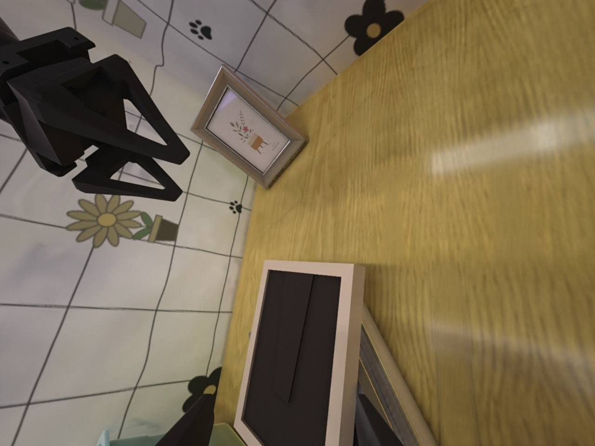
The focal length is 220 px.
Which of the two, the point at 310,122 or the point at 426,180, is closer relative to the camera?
the point at 426,180

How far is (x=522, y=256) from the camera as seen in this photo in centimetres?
17.3

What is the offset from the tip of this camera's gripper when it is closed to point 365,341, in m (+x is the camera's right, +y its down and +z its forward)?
(0.075, 0.048, 0.138)

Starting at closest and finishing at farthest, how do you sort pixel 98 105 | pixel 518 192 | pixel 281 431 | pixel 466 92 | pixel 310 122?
pixel 98 105 → pixel 518 192 → pixel 281 431 → pixel 466 92 → pixel 310 122

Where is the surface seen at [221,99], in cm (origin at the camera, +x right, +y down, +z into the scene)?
(-14.5, -23.4, 42.3)

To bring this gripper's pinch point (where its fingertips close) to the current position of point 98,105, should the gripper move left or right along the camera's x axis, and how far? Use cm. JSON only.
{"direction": "left", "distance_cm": 12.9}

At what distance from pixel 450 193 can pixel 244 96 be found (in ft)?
1.24

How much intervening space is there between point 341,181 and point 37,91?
1.000 feet

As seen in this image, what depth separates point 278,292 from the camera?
0.872 ft

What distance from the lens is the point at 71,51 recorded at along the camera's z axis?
14.6 centimetres

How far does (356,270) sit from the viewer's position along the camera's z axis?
19.7 centimetres

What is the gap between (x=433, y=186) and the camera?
0.779 feet

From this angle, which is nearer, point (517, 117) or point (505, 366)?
point (505, 366)

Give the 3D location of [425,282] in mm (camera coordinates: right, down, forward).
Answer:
(124, 58, 218)

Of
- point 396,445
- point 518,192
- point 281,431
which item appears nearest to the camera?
point 396,445

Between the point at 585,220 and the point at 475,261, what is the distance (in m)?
0.07

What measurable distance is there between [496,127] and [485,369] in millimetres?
209

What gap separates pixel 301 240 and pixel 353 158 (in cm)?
15.4

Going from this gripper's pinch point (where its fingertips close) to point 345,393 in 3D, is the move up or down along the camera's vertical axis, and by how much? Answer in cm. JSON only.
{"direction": "down", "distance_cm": 5.9}

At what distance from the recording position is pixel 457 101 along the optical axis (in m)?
0.24

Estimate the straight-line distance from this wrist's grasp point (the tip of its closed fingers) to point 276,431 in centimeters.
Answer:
17.4

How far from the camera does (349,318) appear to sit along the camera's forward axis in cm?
18.4

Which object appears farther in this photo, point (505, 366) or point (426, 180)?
point (426, 180)

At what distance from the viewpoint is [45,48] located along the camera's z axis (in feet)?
0.46

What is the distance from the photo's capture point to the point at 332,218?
0.34 m

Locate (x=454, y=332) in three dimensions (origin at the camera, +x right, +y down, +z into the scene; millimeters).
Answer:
(134, 93, 190)

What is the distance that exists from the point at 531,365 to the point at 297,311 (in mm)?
178
